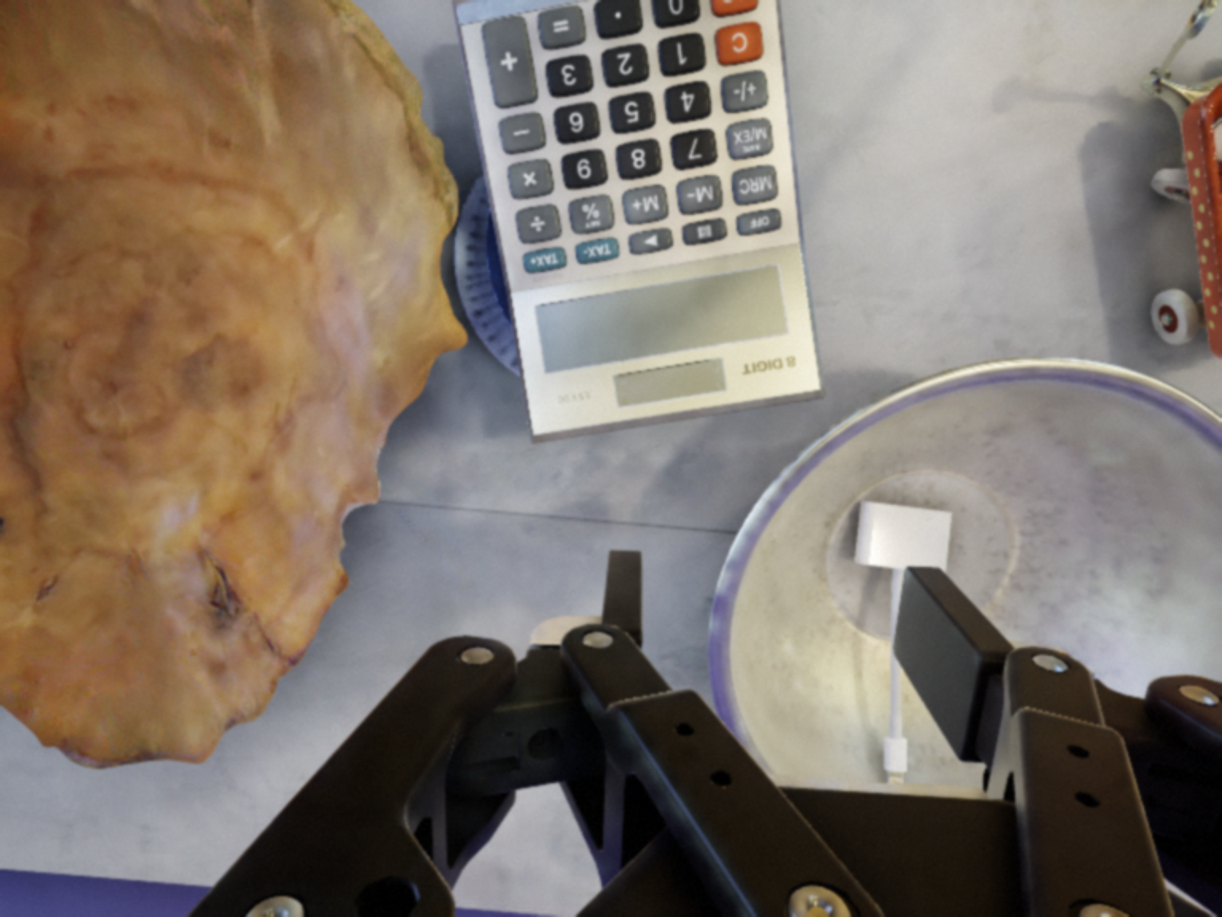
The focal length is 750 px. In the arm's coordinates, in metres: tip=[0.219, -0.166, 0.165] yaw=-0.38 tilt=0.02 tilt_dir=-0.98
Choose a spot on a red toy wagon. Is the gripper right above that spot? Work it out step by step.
Red toy wagon: at (1205, 188)
Going straight down, the gripper lands at: (701, 422)
Offset right in the picture: about 0.158 m
Offset up in the picture: about 0.098 m
Picture right, in the arm's axes = (cos(yaw), sin(yaw)) = (cos(-0.38), sin(-0.38)) = (0.929, -0.371)
Picture up, in the arm's axes = (-sin(yaw), cos(yaw)) = (0.371, 0.929)
Move = offset right * picture right + offset up * picture up = 0.158 * (0.929, -0.371) + 0.098 * (0.371, 0.929) = (0.183, 0.032) m
New position = tip + move = (0.219, -0.166) + (0.183, 0.032) = (0.402, -0.134) m
Distance to move = sqrt(0.183^2 + 0.032^2) = 0.186 m
Lined up (within 0.02 m)? 0.186 >= 0.02, so no
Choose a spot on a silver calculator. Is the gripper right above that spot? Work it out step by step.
Silver calculator: at (635, 124)
Going straight down, the gripper lands at: (701, 422)
Offset right in the picture: about -0.033 m
Offset up in the picture: about 0.107 m
Picture right, in the arm's axes = (cos(yaw), sin(yaw)) = (cos(-0.38), sin(-0.38)) = (0.929, -0.371)
Picture up, in the arm's axes = (-sin(yaw), cos(yaw)) = (0.371, 0.929)
Move = offset right * picture right + offset up * picture up = -0.033 * (0.929, -0.371) + 0.107 * (0.371, 0.929) = (0.009, 0.112) m
New position = tip + move = (0.219, -0.166) + (0.009, 0.112) = (0.228, -0.054) m
Distance to move = sqrt(0.009^2 + 0.112^2) = 0.112 m
Lined up (within 0.02 m)? 0.112 >= 0.02, so no
